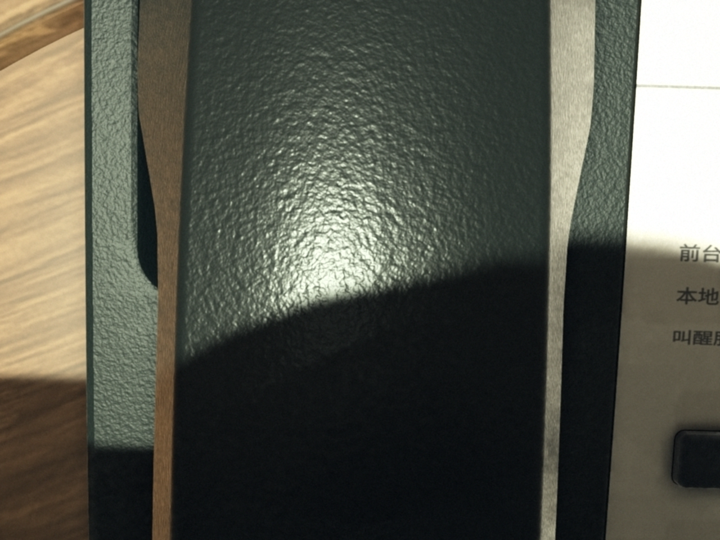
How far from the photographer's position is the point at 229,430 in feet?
0.20

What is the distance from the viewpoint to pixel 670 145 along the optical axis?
0.333 ft

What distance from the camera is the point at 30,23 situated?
5.51 inches

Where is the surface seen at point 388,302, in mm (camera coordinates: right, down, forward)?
(2, 2, 58)

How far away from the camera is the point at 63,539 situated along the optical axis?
5.90 inches

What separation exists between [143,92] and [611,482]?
7.6cm

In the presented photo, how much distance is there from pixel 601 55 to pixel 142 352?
0.07 m

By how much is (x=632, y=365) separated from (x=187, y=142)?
6.9 cm

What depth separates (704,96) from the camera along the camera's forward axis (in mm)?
101

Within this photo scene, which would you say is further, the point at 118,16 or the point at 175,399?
the point at 118,16

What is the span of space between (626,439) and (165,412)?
6.6cm

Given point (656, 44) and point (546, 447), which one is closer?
point (546, 447)

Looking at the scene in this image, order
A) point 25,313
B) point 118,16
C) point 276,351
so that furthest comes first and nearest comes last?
point 25,313 > point 118,16 > point 276,351

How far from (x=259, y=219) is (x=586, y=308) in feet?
0.19

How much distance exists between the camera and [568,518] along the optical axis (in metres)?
0.11

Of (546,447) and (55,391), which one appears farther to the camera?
(55,391)

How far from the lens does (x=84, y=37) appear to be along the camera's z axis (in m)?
0.10

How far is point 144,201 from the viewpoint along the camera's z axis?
103 mm

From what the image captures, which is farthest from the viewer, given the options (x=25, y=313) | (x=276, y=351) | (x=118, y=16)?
(x=25, y=313)

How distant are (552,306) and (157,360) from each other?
3.3 centimetres

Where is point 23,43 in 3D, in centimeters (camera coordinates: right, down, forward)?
(-5.9, -4.0, 14.3)

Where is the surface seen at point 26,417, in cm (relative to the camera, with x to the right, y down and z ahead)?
(-6.1, 2.7, 14.9)

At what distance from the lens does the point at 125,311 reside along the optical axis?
0.10 meters
